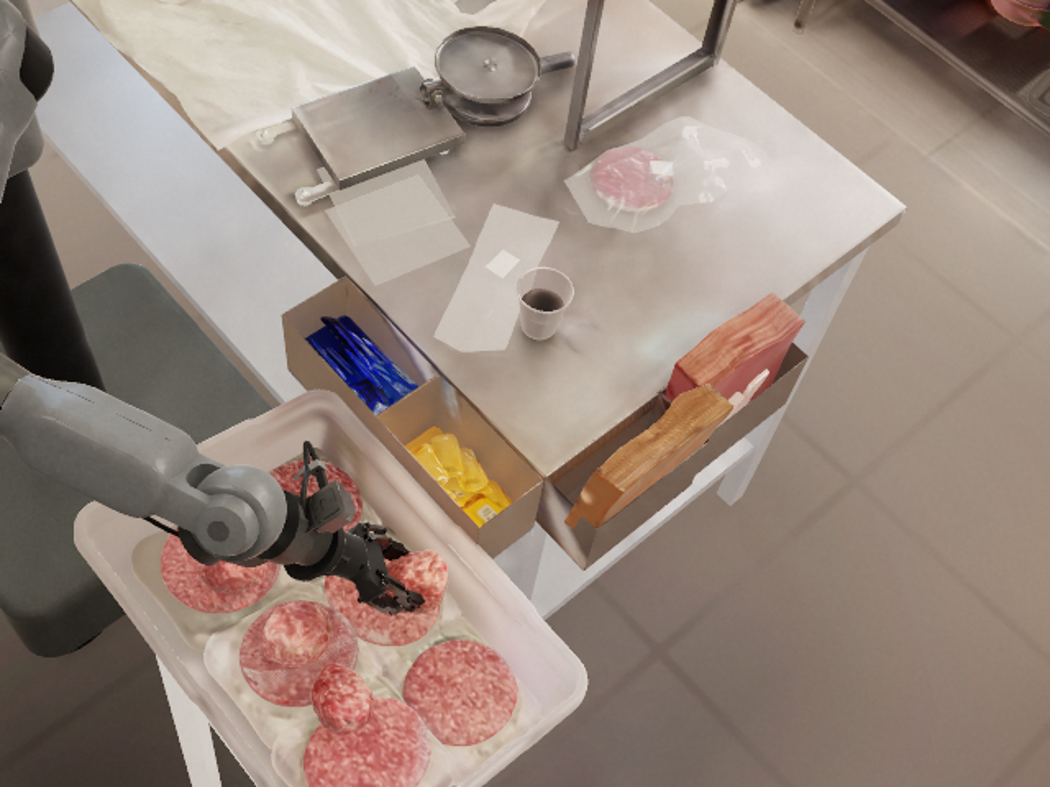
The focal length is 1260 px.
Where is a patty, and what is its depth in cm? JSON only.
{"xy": [471, 681], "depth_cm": 155.7}
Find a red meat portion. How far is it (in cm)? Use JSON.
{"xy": [424, 579], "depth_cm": 147.1}
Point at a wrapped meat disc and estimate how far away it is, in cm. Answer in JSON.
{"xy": [629, 195], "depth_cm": 181.4}
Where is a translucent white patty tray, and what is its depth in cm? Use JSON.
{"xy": [305, 412], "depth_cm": 167.7}
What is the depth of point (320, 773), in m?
1.431
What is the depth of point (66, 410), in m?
1.226
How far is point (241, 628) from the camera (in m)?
1.530
